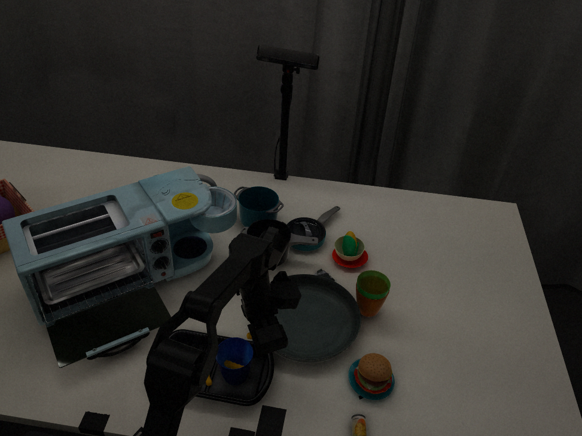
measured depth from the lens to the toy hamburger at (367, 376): 1.07 meters.
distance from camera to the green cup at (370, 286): 1.27 meters.
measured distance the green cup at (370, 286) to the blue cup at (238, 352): 0.36 meters.
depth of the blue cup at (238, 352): 1.12 meters.
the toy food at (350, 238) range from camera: 1.38 meters.
